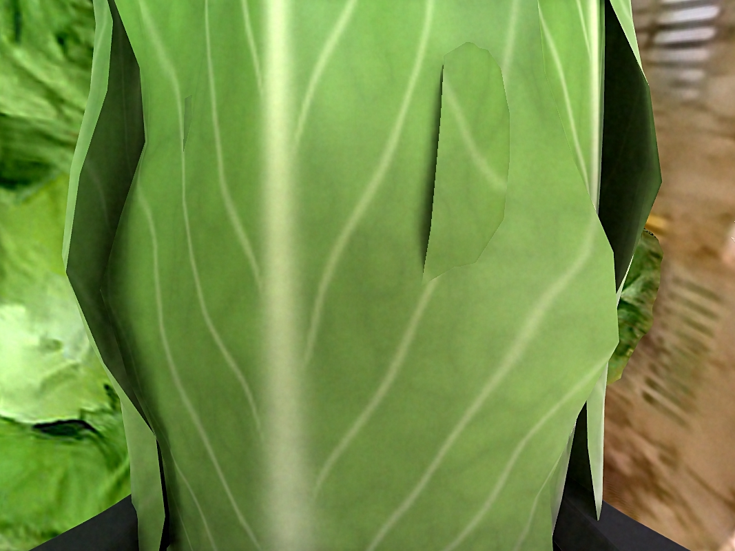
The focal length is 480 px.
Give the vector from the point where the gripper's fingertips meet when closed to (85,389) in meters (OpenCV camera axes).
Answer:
(-0.111, 0.001, 0.082)

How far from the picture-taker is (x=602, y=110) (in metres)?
0.06

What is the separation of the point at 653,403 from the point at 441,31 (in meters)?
0.36

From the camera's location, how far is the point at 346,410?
5.1 centimetres

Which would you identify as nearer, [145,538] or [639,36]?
[145,538]

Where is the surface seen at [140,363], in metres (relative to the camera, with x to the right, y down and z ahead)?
(-0.030, 0.012, 0.065)

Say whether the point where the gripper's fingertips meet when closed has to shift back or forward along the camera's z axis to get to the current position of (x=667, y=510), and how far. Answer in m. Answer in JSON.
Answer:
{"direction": "forward", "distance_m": 0.185}

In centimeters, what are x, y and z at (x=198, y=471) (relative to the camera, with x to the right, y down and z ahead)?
(-2.2, 2.5, 6.2)

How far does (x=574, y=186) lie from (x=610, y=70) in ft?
0.12

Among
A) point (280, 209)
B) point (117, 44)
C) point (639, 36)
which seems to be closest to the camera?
point (280, 209)

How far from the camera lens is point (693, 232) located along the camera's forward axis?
28.6 cm

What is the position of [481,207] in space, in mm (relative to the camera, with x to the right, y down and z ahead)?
(11, -7, 47)

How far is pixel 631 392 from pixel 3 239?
379 mm

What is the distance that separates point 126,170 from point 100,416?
0.16 m

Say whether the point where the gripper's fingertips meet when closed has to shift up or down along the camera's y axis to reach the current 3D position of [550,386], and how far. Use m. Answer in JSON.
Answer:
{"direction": "up", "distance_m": 0.031}

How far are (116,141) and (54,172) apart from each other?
14.5 cm

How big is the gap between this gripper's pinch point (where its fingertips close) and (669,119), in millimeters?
301

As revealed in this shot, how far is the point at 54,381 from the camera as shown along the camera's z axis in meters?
0.19

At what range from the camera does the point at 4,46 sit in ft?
0.56

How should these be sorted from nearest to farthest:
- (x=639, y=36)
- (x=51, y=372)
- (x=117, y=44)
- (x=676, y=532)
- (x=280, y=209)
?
(x=280, y=209), (x=117, y=44), (x=51, y=372), (x=676, y=532), (x=639, y=36)

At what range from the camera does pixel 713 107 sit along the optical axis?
0.27 m

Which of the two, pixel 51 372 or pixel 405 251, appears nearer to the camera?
pixel 405 251

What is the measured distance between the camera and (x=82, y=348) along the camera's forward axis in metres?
0.19

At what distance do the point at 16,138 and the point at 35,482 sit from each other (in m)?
0.14

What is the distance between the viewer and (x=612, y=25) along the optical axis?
0.237 feet

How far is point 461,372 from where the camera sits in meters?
0.05
